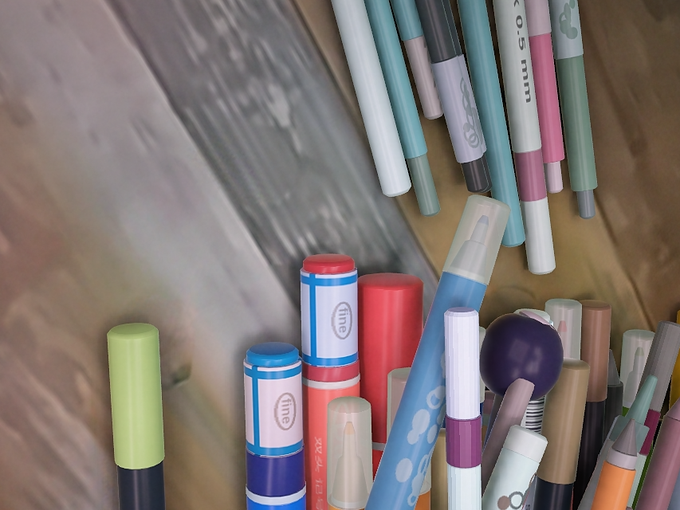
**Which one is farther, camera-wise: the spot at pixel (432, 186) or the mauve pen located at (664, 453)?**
Farther: the mauve pen located at (664, 453)

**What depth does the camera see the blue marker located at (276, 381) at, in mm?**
It's about 233 mm away.

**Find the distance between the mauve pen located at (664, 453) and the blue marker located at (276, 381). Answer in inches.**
6.0 in or so.

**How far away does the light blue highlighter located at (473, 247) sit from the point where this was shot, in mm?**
I'd say 230 mm.

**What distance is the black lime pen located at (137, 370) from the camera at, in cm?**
Looks like 21.8 cm.

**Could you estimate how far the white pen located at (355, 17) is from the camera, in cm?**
23.7 cm or so.

